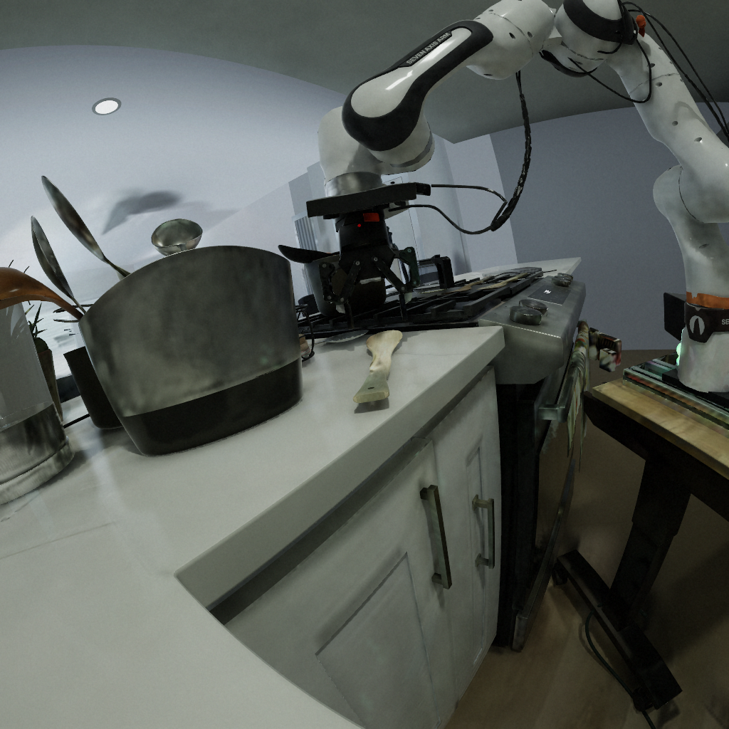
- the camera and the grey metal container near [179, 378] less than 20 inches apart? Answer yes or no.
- Yes
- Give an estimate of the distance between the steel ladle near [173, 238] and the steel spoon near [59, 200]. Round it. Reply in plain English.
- Around 9 inches.
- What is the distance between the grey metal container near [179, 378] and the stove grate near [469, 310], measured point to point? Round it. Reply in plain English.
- It comes to 17 inches.
